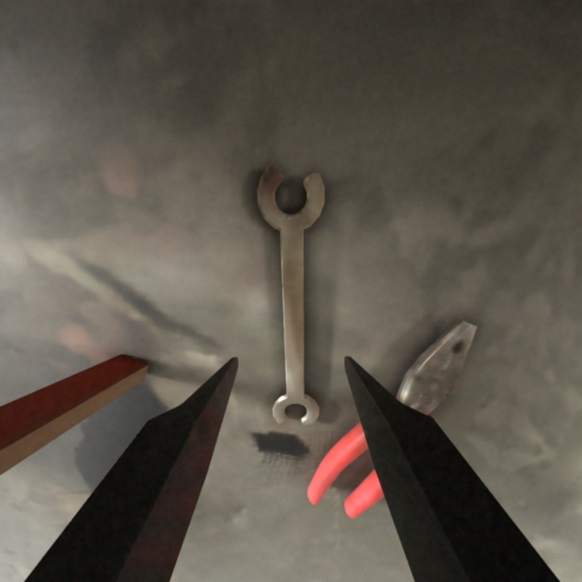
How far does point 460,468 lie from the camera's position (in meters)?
0.035

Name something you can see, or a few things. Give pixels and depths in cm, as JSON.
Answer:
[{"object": "spanner", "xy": [290, 274], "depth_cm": 10.5}, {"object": "red handled pliers", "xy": [431, 370], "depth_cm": 11.6}, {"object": "brown rod", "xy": [17, 437], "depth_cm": 6.9}]

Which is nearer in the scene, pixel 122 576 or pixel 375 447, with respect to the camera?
pixel 122 576

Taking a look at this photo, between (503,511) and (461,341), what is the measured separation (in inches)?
4.37

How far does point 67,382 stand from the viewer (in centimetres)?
9.6

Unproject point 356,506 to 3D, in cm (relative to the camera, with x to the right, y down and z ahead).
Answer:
(5.8, 19.3, 15.5)

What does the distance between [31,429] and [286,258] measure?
0.136 m

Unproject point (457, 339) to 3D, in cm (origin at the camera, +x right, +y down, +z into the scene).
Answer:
(10.8, 3.2, 11.2)

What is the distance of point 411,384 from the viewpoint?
0.395 ft

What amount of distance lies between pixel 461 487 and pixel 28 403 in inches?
6.44

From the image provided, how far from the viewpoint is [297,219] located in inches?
3.79

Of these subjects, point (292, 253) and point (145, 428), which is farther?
point (292, 253)

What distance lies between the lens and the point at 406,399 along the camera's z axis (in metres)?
0.123

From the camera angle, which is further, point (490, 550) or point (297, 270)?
point (297, 270)

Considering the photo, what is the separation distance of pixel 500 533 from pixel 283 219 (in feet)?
0.364

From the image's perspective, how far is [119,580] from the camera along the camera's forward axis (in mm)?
24

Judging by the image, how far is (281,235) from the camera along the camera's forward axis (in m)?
0.099

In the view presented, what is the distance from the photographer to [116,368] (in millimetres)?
116
